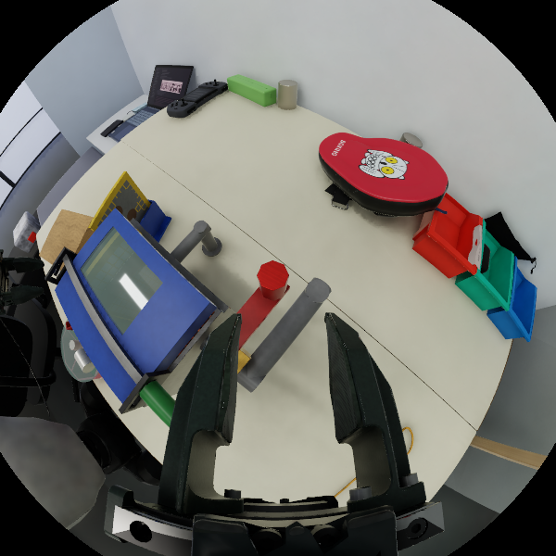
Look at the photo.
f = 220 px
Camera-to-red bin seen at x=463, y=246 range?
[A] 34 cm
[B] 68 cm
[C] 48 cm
A

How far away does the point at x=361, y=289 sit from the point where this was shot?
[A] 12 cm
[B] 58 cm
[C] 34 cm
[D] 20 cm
C

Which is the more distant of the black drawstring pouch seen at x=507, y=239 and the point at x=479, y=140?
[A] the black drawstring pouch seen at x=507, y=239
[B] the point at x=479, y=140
A

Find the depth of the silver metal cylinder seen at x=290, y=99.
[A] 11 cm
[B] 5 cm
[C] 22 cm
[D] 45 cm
D

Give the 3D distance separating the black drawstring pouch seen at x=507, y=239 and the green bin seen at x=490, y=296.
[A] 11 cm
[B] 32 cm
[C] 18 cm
C

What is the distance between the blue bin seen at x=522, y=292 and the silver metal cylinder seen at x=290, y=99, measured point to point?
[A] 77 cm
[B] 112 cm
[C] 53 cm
A

